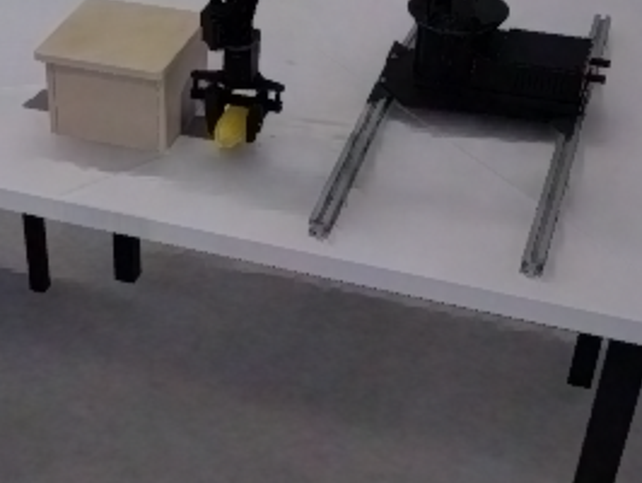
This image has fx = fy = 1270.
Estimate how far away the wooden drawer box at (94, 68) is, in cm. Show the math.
Actual span ≈ 16.6 cm
Edge pixels: (33, 58), (185, 83)
Span in pixels = √((185 - 33)² + (83 - 58)²) = 154 px
Depth = focal length · actual span / span in pixels = 1270 · 16.6 / 154 = 136.9 cm
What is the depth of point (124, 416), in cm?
212.9
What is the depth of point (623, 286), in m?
1.191
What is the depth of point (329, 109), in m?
1.464
